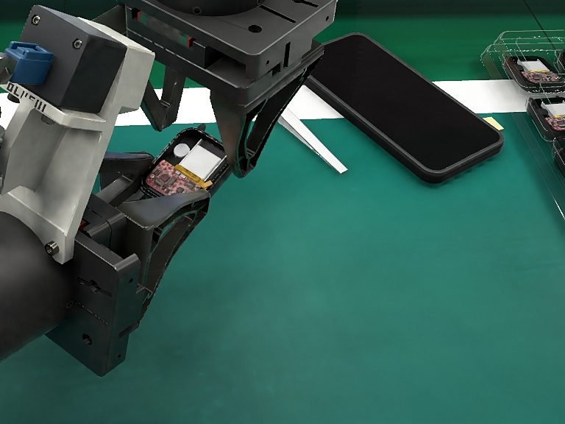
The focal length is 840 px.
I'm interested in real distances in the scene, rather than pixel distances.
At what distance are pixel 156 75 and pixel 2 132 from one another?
1.100 ft

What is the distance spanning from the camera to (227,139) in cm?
39.4

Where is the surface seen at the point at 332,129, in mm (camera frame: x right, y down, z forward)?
(36, -59, 609)

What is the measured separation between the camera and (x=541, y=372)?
1.576ft

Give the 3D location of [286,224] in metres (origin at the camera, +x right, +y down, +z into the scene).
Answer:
(0.003, 0.008, 0.540)

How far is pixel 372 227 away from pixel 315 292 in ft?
0.223

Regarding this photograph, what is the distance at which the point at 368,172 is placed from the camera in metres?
0.581

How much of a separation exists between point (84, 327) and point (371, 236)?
234 mm

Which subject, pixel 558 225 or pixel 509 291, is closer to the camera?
pixel 509 291

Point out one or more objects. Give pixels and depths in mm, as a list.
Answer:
- black phone (401, 93): 630 mm
- silver fine tipped tweezers (302, 133): 593 mm

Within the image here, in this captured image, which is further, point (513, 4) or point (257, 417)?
point (513, 4)

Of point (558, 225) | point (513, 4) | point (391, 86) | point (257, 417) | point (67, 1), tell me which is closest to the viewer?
point (257, 417)

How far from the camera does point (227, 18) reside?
0.353m

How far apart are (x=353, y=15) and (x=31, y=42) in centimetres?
45.1

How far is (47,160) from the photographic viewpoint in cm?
33.4

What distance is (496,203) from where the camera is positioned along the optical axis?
1.878ft

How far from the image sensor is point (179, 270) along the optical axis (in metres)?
0.506

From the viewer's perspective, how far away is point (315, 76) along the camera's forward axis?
0.635m
